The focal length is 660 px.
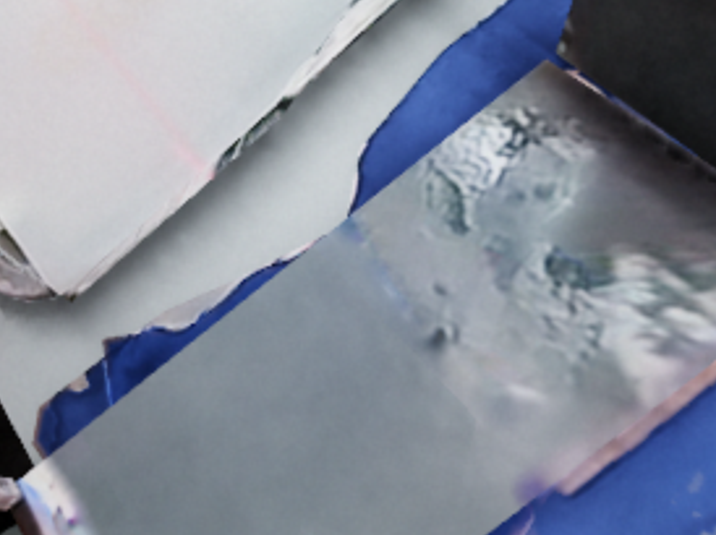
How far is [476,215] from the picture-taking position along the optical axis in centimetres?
20.7

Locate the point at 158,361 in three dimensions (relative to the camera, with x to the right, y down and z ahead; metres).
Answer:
(-0.070, 0.033, 0.214)

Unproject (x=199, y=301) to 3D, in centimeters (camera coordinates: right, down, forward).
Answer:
(-5.7, 1.2, 22.2)

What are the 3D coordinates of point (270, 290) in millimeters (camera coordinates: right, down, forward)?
(-29, 8, 203)

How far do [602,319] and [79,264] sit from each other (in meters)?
0.16

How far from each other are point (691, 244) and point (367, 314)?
3.43 inches

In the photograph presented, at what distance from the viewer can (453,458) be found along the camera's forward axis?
17.9 centimetres

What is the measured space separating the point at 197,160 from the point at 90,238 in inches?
1.76

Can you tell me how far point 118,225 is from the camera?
21.0 centimetres

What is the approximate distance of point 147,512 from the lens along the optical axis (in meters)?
0.18

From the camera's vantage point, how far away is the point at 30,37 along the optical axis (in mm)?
250

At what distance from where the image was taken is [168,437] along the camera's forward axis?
0.19 metres

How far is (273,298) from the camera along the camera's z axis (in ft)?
0.66

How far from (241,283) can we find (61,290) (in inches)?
2.38

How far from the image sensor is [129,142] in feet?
0.74

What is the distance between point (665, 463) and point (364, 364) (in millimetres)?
83

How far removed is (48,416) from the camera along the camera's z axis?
0.21 m
